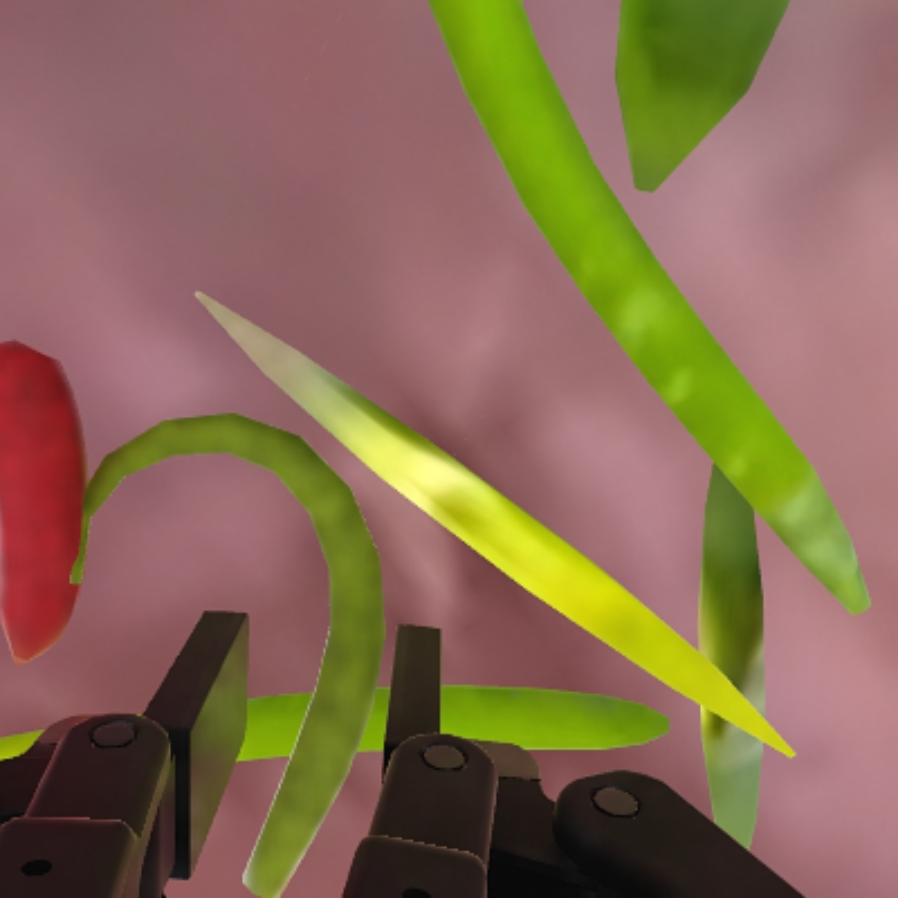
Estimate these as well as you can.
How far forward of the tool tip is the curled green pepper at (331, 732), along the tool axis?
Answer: 18 millimetres
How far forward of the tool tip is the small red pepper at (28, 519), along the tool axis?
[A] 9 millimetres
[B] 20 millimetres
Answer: B
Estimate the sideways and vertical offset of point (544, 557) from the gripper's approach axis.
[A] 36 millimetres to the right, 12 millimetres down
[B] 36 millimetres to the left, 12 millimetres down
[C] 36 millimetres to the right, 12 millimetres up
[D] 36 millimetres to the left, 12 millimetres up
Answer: C
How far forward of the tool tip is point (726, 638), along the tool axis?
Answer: 25 millimetres
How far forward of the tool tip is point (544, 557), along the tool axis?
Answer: 23 millimetres
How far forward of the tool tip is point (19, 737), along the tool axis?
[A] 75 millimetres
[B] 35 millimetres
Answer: B
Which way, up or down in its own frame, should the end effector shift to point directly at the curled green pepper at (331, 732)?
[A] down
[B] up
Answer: A
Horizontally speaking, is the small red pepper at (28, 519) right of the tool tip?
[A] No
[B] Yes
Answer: A
